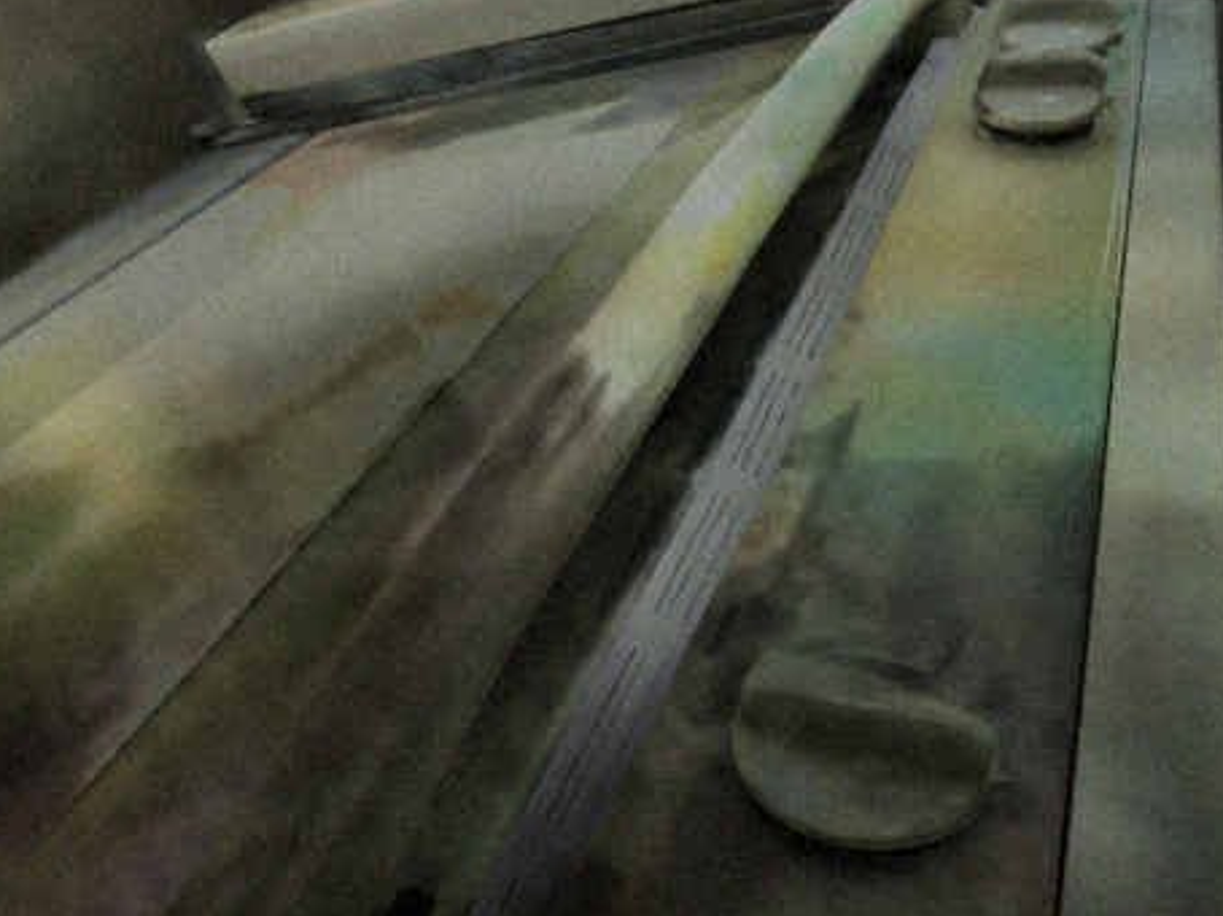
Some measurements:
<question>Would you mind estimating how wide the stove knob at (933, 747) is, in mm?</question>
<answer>53 mm</answer>
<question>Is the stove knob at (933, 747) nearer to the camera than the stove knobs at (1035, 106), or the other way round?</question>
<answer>The stove knob</answer>
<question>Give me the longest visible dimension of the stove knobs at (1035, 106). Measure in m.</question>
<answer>0.060 m</answer>
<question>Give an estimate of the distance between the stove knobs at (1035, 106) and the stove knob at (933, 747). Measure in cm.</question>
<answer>33.4 cm</answer>
